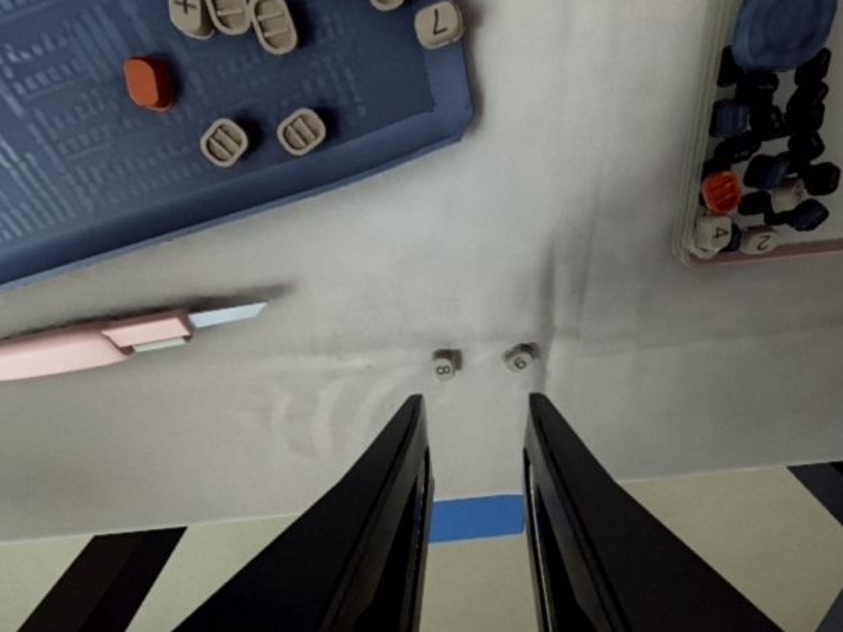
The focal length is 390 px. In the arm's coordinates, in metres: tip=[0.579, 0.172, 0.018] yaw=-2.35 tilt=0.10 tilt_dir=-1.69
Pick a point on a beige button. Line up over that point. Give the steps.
Beige button: pixel (436, 21)
Spot straight below the gripper: (464, 332)
Offset right in the picture ~ -0.004 m
Offset up in the picture ~ 0.086 m
Picture right, in the arm's axes = (cos(yaw), sin(yaw)) = (cos(-2.35), sin(-2.35)) = (-0.703, -0.711)
Picture up, in the arm's axes = (-sin(yaw), cos(yaw)) = (0.711, -0.703)
Move = offset right * picture right + offset up * picture up = -0.004 * (-0.703, -0.711) + 0.086 * (0.711, -0.703) = (0.064, -0.058) m
New position = tip + move = (0.579, 0.172) + (0.064, -0.058) = (0.643, 0.114) m
Distance to move = sqrt(0.064**2 + (-0.058)**2) = 0.086 m
Lined up before moving (within 0.02 m)? 0.086 >= 0.02, so no
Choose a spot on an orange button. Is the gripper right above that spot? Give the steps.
Orange button: pixel (140, 71)
Spot straight below the gripper: (464, 332)
Offset right in the picture ~ -0.072 m
Offset up in the picture ~ 0.078 m
Picture right, in the arm's axes = (cos(yaw), sin(yaw)) = (cos(-2.35), sin(-2.35)) = (-0.703, -0.711)
Picture up, in the arm's axes = (-sin(yaw), cos(yaw)) = (0.711, -0.703)
Move = offset right * picture right + offset up * picture up = -0.072 * (-0.703, -0.711) + 0.078 * (0.711, -0.703) = (0.106, -0.004) m
New position = tip + move = (0.579, 0.172) + (0.106, -0.004) = (0.685, 0.168) m
Distance to move = sqrt(0.106**2 + (-0.004)**2) = 0.106 m
Lined up (within 0.02 m)? 0.106 >= 0.02, so no
